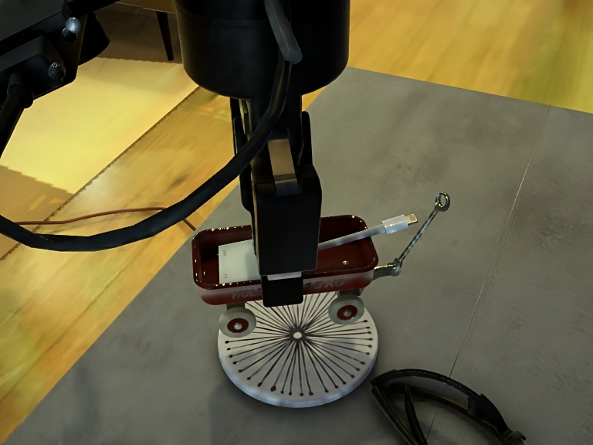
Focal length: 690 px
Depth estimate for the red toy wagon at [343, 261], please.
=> 39.5cm
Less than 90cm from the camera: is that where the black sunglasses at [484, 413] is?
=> yes
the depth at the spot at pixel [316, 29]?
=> 27.1cm
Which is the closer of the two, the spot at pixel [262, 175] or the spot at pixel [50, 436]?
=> the spot at pixel [262, 175]
